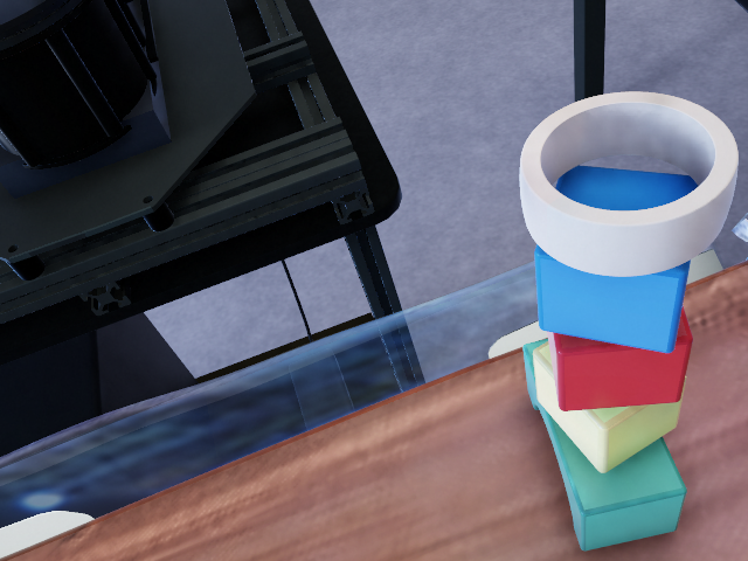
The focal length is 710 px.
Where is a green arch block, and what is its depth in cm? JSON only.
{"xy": [629, 487], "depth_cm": 20.1}
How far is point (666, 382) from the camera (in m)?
0.175
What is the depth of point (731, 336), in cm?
25.8
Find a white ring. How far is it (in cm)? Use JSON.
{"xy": [680, 224], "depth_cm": 13.0}
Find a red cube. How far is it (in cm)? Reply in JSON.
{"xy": [584, 372], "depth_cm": 17.3}
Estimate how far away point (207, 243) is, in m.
0.365
